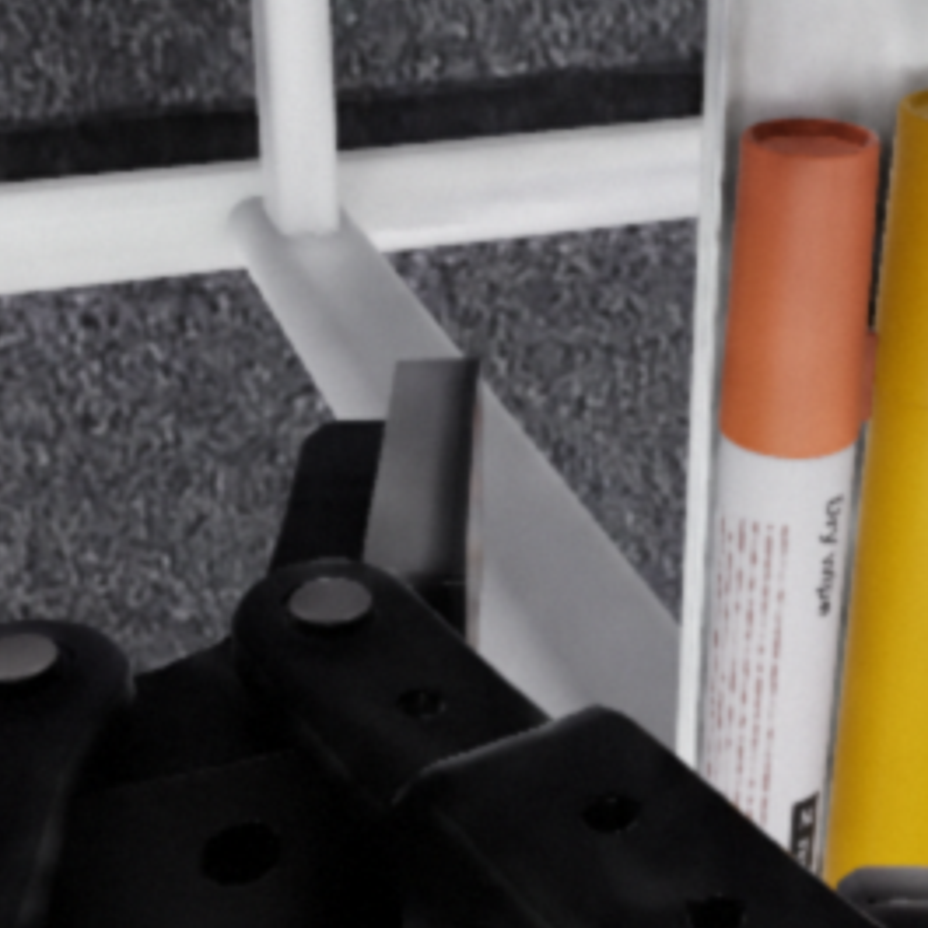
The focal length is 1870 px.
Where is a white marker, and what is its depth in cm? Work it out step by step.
Pixel: (768, 712)
Edge pixels: (707, 648), (836, 658)
Apparent size = sqrt((836 - 707)^2 + (658 - 648)^2) = 129 px
Real size: about 1.8 cm
Depth = focal length * real size / apparent size = 1870 * 1.8 / 129 = 26.1 cm
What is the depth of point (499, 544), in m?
0.607
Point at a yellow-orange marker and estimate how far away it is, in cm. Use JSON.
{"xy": [908, 576], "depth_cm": 25.9}
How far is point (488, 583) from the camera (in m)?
0.588
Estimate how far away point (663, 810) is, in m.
0.090
